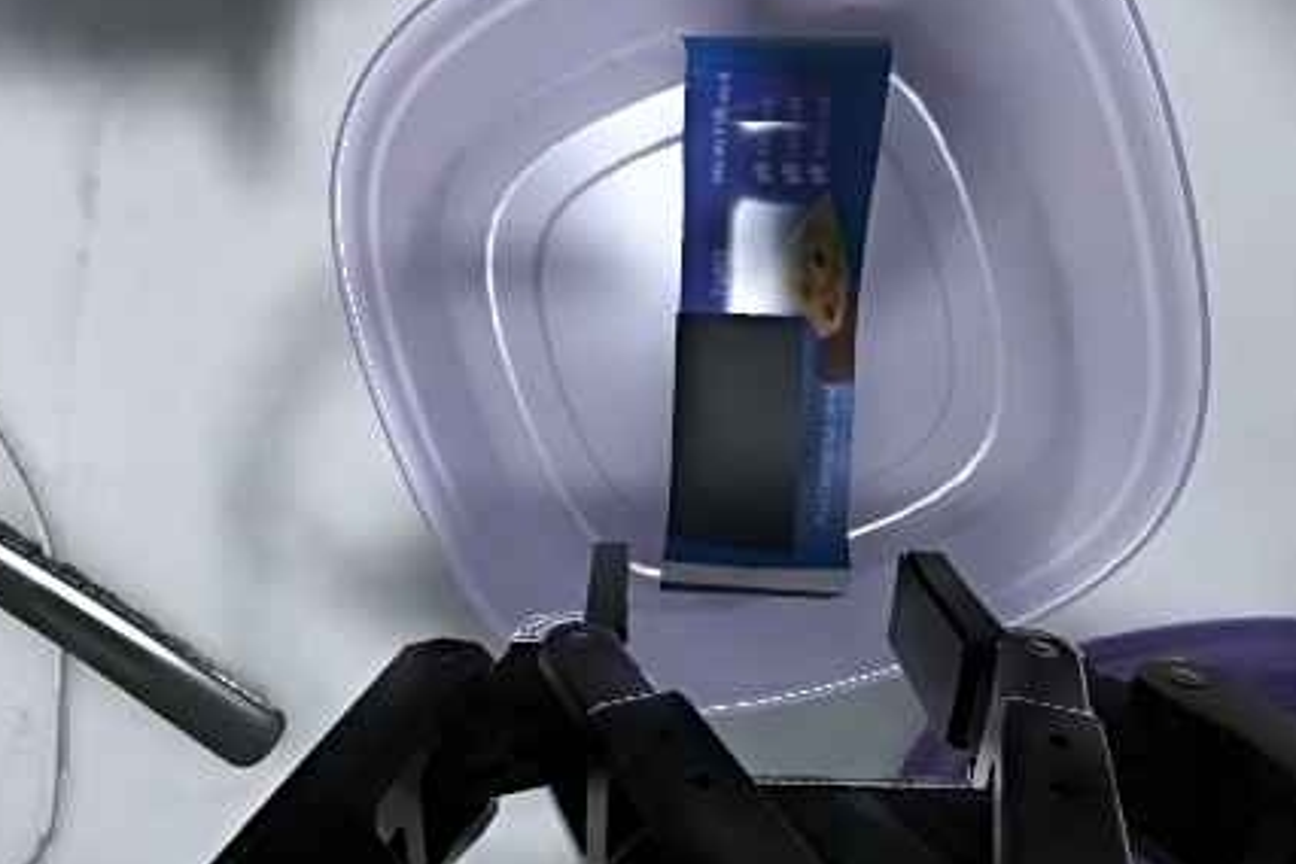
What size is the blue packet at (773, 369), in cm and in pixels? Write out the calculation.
Real size ≈ 13.4 cm
Endpoints: (764, 596), (787, 36)
Size in pixels = √((787 − 764)² + (596 − 36)²) = 560 px
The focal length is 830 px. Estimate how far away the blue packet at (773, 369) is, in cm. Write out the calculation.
Distance from the camera = focal length × real size / size in pixels = 830 × 13.4 / 560 = 19.9 cm
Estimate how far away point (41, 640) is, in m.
0.251
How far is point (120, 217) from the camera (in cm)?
22.5
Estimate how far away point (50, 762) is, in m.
0.256
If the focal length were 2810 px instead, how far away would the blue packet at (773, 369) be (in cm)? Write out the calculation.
Distance from the camera = focal length × real size / size in pixels = 2810 × 13.4 / 560 = 67.2 cm
